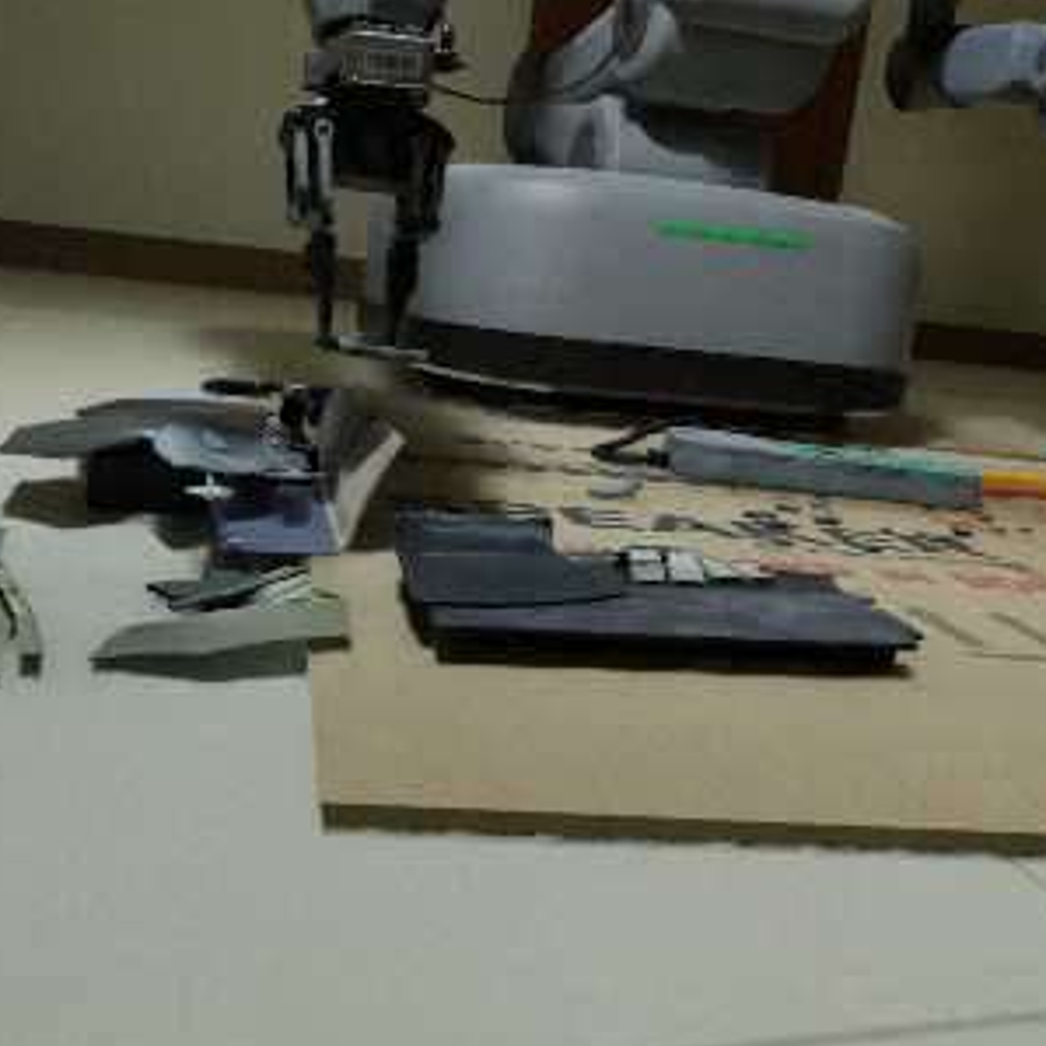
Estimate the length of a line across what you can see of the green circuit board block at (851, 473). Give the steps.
Physical size ~ 26.7 cm
Edge pixels: (626, 433), (975, 496)
Apparent size = sqrt((975 - 626)**2 + (496 - 433)**2) = 355 px
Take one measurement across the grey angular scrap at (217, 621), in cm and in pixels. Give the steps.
Physical size ~ 9.0 cm
Edge pixels: (112, 635), (349, 605)
Apparent size = sqrt((349 - 112)**2 + (635 - 605)**2) = 239 px
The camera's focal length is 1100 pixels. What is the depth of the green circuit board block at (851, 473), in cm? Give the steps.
Distance from the camera = focal length * physical size / apparent size = 1100 * 26.7 / 355 = 82.7 cm
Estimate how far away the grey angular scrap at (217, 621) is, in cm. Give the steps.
Distance from the camera = focal length * physical size / apparent size = 1100 * 9.0 / 239 = 41.4 cm
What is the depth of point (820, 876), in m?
0.302
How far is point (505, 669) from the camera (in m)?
0.406
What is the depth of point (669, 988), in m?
0.247
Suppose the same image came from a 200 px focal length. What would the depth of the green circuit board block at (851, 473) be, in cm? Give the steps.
Distance from the camera = focal length * physical size / apparent size = 200 * 26.7 / 355 = 15.0 cm
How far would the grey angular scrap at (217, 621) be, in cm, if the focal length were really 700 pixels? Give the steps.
Distance from the camera = focal length * physical size / apparent size = 700 * 9.0 / 239 = 26.4 cm
